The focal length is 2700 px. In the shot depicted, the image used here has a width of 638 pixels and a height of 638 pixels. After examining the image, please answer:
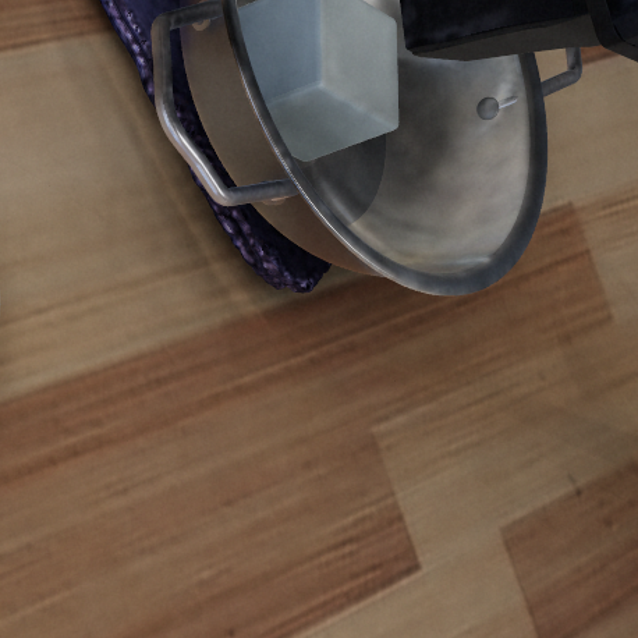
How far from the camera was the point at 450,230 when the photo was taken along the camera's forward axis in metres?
0.539

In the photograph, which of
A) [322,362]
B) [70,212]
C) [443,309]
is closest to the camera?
[70,212]

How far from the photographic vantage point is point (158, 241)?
1.681 feet

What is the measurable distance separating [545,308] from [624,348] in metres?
0.031

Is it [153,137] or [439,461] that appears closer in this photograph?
[153,137]

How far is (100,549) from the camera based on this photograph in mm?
478

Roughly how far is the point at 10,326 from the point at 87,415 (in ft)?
0.073

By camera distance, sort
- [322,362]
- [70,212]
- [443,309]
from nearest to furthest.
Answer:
1. [70,212]
2. [322,362]
3. [443,309]

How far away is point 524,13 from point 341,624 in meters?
0.136

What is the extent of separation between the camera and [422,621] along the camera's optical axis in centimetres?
54.4

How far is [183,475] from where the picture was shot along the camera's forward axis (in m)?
0.500

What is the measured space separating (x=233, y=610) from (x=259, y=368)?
0.051m

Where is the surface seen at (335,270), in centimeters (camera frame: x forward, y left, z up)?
(55.3, -0.3, 1.0)

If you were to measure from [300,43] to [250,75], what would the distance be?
3.3 cm

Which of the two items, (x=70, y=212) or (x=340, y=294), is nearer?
(x=70, y=212)

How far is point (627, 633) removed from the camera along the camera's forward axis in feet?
1.971

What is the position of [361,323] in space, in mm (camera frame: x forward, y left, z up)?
(555, -9, -1)

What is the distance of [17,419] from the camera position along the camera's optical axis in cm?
47.1

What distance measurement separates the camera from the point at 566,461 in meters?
0.600

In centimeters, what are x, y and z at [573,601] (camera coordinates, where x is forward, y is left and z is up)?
(58.7, -5.5, -6.1)

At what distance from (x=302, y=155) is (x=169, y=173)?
0.088 feet

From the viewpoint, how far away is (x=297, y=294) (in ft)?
1.775
